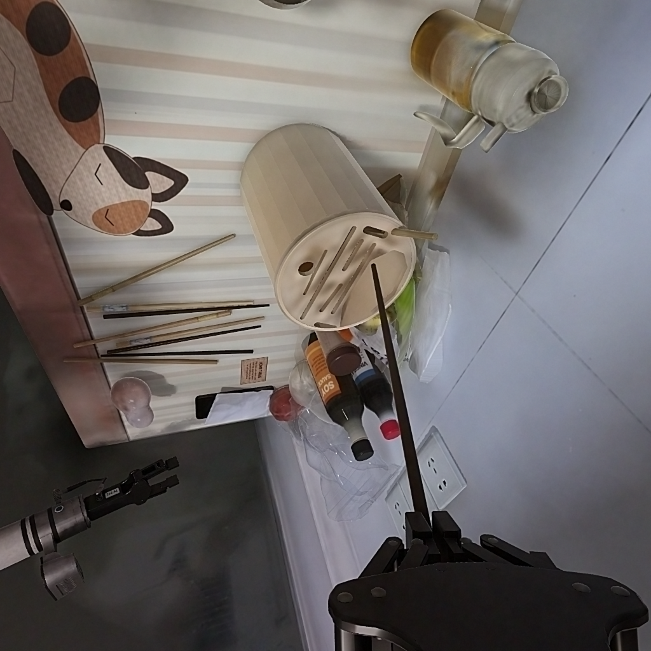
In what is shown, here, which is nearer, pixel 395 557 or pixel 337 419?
pixel 395 557

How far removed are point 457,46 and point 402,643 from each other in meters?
0.465

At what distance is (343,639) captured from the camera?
109 mm

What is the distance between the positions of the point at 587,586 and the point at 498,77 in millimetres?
376

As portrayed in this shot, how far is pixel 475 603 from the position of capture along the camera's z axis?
109 millimetres

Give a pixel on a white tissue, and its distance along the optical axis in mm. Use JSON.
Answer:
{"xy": [255, 404], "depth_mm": 841}

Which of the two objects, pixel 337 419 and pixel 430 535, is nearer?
pixel 430 535

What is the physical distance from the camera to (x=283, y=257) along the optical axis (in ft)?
1.163

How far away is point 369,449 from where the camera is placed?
599 mm

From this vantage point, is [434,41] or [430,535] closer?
[430,535]

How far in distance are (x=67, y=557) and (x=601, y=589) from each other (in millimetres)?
678

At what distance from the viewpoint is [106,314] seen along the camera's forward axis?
22.63 inches

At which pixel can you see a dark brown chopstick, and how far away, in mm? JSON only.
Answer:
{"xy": [413, 468], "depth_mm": 200}

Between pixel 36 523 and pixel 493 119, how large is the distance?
81.2 centimetres

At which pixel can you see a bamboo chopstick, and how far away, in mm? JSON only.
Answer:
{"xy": [176, 333], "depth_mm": 637}

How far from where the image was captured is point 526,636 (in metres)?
0.096

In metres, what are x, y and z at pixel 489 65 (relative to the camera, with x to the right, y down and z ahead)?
(0.147, -0.234, 0.348)

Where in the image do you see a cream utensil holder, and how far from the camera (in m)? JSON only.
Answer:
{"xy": [320, 222], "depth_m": 0.341}

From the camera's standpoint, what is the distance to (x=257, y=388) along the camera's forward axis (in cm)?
81.9

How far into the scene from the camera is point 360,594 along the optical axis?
0.375 ft

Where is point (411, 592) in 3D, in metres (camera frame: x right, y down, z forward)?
(0.025, 0.079, 0.114)
